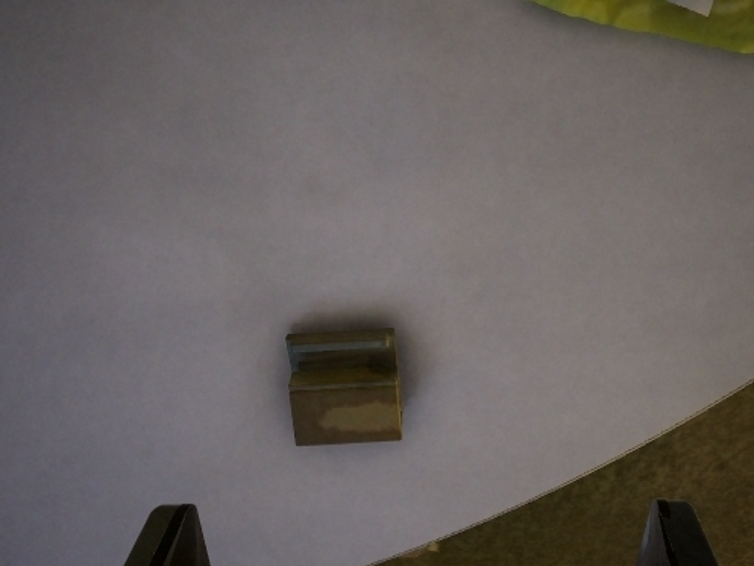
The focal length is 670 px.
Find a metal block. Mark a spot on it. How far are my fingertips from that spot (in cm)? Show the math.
Where the fingertips would meet: at (421, 501), depth ~ 12.1 cm
Metal block: at (367, 408), depth ~ 26.4 cm
Ahead = object depth - fingertip depth = 26.4 - 12.1 = 14.3 cm
Right of the fingertips ~ -2.3 cm
Down from the fingertips ~ 0.6 cm
Straight-line distance = sqrt(ahead**2 + right**2 + down**2) = sqrt(14.3**2 + (-2.3)**2 + 0.6**2) = 14.5 cm
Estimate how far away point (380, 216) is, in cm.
24.3
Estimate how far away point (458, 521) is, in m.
0.320
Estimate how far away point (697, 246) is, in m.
0.252
